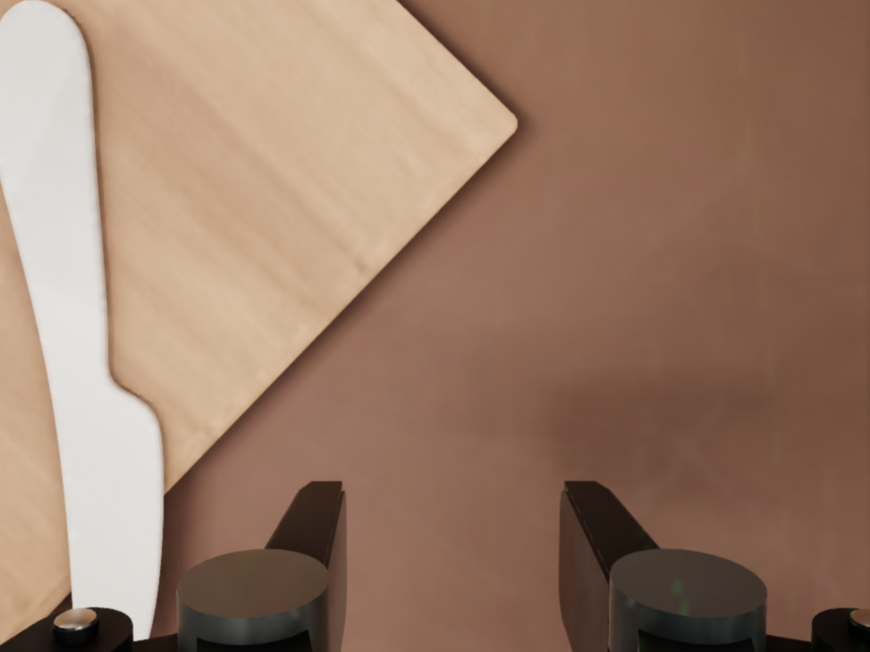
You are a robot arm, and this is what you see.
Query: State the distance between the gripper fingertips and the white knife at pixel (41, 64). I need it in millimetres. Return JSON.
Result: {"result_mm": 154}
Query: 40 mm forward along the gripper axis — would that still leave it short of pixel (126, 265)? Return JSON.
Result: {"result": true}
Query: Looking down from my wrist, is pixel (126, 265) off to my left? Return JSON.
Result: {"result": true}
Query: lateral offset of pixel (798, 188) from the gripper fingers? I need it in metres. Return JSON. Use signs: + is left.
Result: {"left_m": -0.098}
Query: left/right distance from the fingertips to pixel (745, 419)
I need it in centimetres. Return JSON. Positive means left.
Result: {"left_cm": -8.4}
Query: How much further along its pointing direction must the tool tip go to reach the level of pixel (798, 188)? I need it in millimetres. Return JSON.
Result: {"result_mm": 99}
